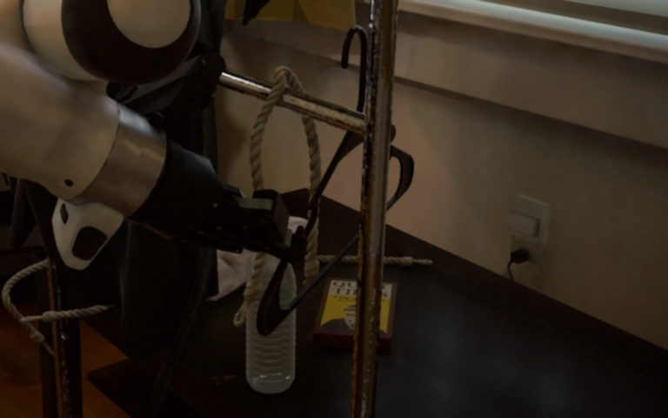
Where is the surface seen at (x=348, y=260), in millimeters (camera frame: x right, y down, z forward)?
(23, 82, 1680)

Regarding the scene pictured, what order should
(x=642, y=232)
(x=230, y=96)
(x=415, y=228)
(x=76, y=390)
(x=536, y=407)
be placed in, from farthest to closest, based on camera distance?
1. (x=230, y=96)
2. (x=415, y=228)
3. (x=642, y=232)
4. (x=76, y=390)
5. (x=536, y=407)

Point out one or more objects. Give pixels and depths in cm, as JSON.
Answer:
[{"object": "black hanger", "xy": [266, 317], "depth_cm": 93.7}, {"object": "twisted rope", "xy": [6, 300], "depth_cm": 153.1}, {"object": "clothing rack", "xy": [364, 369], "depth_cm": 100.1}, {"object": "beige rope", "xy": [279, 82], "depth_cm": 103.2}]

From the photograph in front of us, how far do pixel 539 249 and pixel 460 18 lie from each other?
1.552 feet

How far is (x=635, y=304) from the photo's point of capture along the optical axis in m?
1.941

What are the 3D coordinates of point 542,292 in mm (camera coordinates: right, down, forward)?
(416, 166, 2110)

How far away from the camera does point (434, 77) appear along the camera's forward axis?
2178 mm

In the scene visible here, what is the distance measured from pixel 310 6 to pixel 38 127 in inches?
61.68

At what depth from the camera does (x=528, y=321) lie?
4.967 ft

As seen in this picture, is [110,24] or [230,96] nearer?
[110,24]

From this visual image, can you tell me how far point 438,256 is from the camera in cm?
172.9

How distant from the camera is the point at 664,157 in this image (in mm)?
1829

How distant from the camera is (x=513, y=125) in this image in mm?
2078

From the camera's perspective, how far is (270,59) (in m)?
2.649

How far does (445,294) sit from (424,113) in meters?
0.750

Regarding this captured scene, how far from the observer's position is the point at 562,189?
6.618 feet

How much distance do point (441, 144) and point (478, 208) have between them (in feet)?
0.525

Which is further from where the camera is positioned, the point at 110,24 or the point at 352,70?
the point at 352,70
